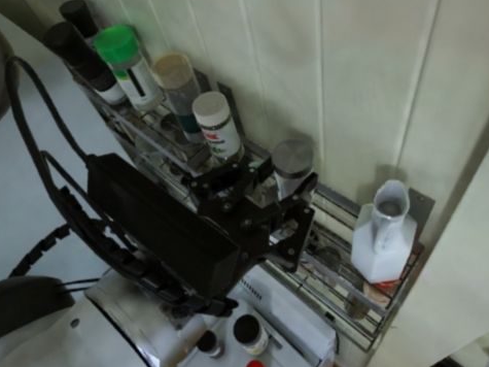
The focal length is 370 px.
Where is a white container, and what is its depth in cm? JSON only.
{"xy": [374, 254], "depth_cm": 33.8}
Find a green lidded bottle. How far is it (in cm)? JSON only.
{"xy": [136, 75], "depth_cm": 54.6}
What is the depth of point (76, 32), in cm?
51.8
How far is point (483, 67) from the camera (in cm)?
21.7
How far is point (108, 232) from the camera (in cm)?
108.2
